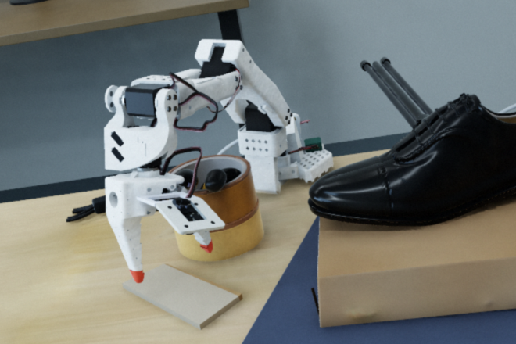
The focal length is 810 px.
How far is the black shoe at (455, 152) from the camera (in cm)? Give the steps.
True size ≈ 10.0 cm
Edge pixels: (445, 104), (468, 212)
Size in the image = sqrt((468 - 445)^2 + (212 - 104)^2) = 110 px
Distance = focal length * true size / size in the image = 810 * 10.0 / 110 = 73.6 cm
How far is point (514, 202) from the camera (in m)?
0.75
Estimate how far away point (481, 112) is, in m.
0.71
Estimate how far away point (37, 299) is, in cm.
84.8
